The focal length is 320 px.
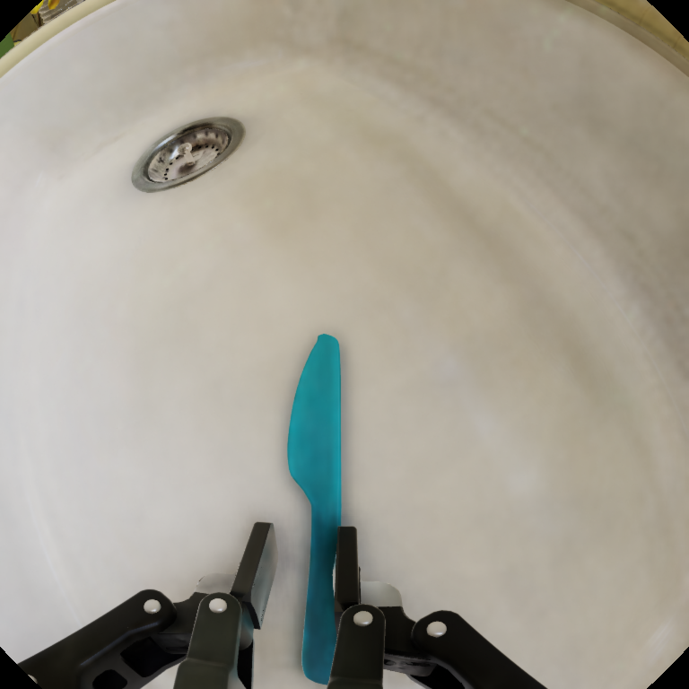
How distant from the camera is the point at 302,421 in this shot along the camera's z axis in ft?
0.433

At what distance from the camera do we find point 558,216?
0.170 metres

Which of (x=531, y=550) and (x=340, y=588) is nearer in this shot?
(x=340, y=588)

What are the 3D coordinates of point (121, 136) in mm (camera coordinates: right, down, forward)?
(-251, -234, 238)

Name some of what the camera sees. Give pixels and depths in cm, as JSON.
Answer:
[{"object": "blue table knife", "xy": [321, 444], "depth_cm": 12.8}]

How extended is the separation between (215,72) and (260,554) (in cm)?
43.6

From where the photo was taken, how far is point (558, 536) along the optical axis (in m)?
0.110

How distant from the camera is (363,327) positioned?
0.496 ft

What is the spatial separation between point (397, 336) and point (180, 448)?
118 mm

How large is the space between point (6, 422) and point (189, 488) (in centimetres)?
15.0

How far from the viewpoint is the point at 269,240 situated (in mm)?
172

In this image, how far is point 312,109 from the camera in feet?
0.752

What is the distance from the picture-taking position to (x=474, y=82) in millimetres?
170

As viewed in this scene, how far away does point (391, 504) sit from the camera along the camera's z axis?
4.80 inches

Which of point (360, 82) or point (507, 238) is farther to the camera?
point (360, 82)

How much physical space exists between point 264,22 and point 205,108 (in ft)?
0.438

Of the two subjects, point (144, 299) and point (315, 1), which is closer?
point (144, 299)

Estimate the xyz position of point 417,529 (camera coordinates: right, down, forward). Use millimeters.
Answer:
(31, 80, 117)
